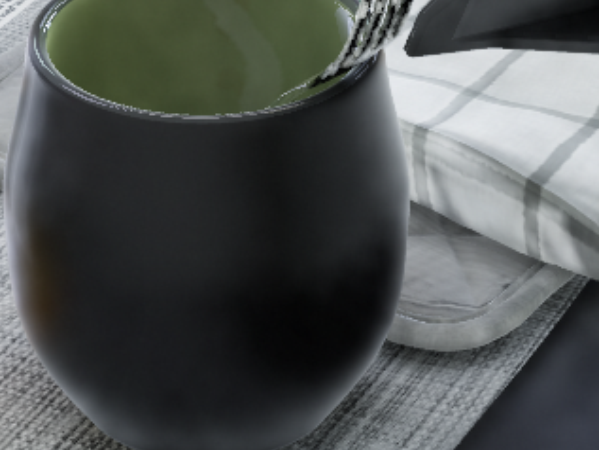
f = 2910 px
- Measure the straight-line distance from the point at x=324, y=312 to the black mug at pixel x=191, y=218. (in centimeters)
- 4.5 cm
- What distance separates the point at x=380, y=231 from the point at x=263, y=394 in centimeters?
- 5.0 cm
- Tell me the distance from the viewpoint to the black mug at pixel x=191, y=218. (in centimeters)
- 69.9 cm
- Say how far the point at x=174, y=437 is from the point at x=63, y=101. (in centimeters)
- 9.5 cm
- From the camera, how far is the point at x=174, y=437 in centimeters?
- 74.0 cm
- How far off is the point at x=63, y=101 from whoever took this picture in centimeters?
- 70.3 cm
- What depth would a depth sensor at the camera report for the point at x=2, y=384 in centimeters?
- 78.7 cm
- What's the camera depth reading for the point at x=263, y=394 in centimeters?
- 72.6 cm
